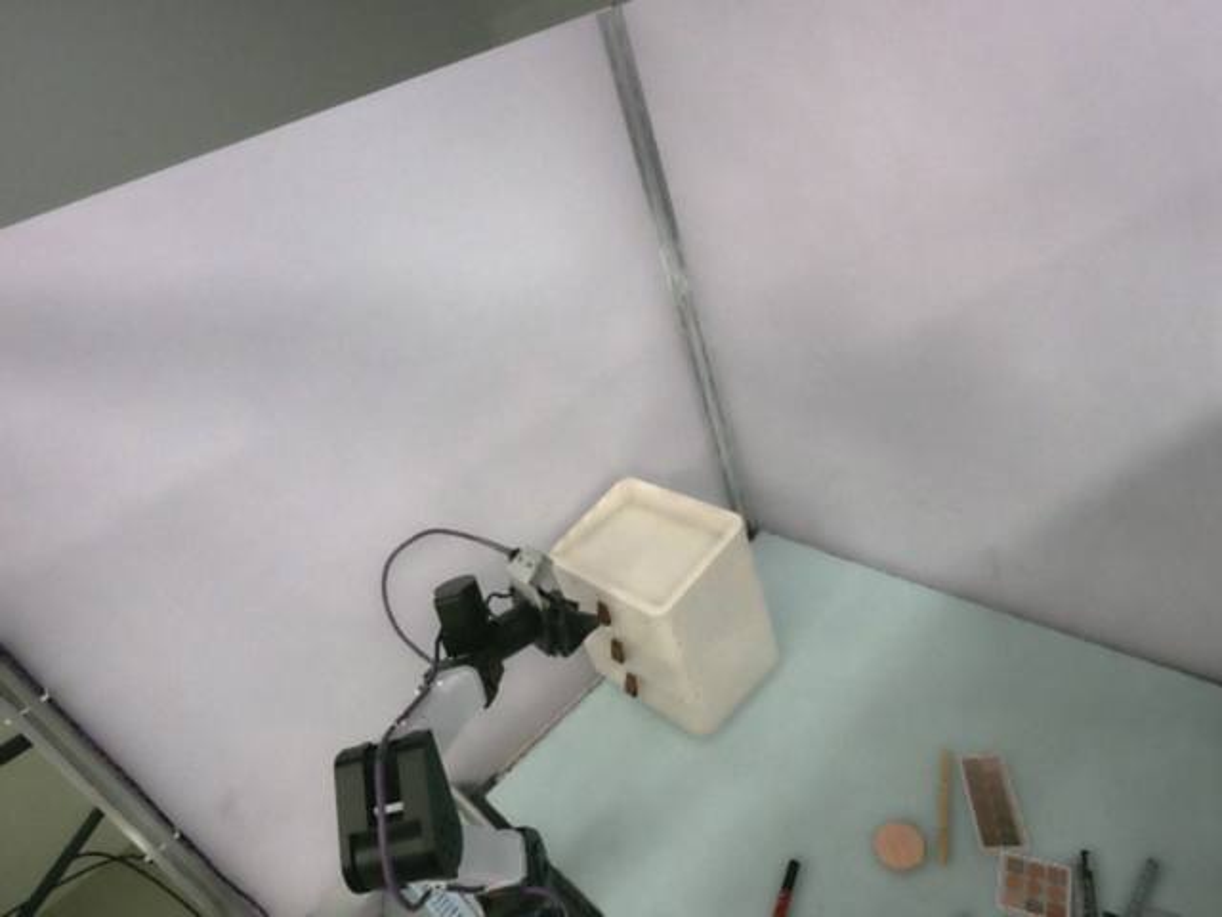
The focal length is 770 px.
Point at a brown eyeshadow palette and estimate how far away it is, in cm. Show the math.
Position in the image: (1003, 828)
Opposite edges: (981, 754), (1005, 851)
Size in the image = √((1005 − 981)² + (851 − 754)²) = 100 px
Physical size ≈ 12.3 cm
Depth = focal length × physical size / size in the image = 770 × 12.3 / 100 = 94.7 cm
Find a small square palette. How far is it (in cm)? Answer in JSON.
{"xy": [1049, 887], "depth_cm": 84.0}
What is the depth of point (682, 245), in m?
1.269
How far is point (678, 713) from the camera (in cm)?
115.9
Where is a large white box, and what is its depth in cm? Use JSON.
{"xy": [680, 665], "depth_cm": 108.1}
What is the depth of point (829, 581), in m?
1.351
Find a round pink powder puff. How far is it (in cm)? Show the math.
Position in the image: (898, 841)
Opposite edges: (884, 861), (916, 829)
Size in the image = √((916 − 884)² + (861 − 829)²) = 45 px
Physical size ≈ 5.7 cm
Depth = focal length × physical size / size in the image = 770 × 5.7 / 45 = 97.5 cm
